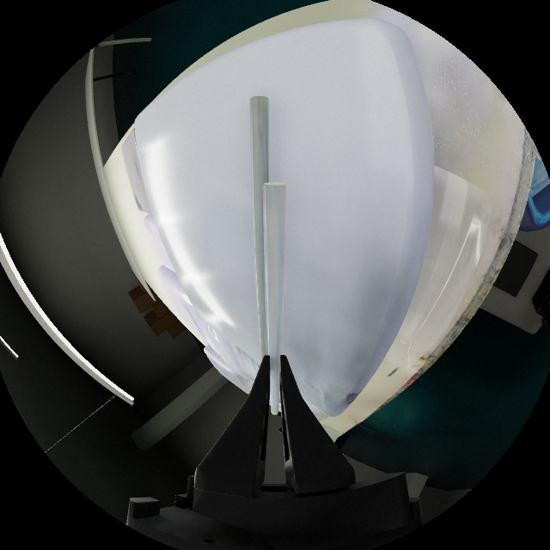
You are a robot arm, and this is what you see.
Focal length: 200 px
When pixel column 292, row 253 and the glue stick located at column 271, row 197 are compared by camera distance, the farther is pixel column 292, row 253.
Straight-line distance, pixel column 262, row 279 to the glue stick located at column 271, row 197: 51 millimeters.
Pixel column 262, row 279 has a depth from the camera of 102 millimeters.
